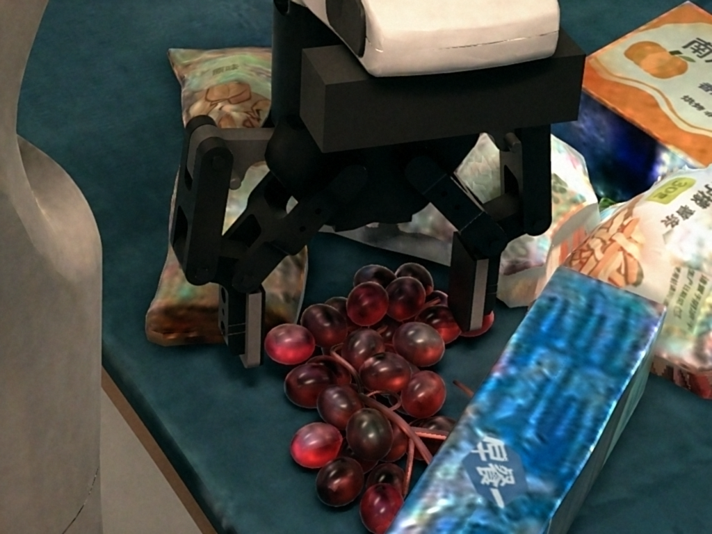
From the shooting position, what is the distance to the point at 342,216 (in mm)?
691

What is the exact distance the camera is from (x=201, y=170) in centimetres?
65.8

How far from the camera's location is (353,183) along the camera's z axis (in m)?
0.673

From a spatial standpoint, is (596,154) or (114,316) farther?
(596,154)

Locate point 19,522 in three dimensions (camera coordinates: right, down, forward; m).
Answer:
(-0.085, 0.065, 0.464)

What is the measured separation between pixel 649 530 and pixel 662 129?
19.5 cm

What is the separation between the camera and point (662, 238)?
2.513 ft

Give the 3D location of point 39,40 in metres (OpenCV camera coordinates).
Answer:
(-0.153, -0.110, 0.889)

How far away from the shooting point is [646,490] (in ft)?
2.362

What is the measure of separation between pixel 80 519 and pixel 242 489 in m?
0.204

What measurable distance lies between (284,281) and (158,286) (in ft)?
0.178

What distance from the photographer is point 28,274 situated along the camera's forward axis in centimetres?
39.8

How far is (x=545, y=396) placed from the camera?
2.229ft

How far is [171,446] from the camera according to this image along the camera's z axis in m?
0.714

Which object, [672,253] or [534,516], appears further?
[672,253]

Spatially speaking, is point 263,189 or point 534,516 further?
point 263,189

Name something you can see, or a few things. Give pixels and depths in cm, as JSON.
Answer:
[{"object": "blue box", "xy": [532, 427], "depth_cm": 66.7}, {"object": "dark red grapes", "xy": [402, 331], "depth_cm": 73.5}]

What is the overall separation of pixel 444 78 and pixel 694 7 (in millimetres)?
331
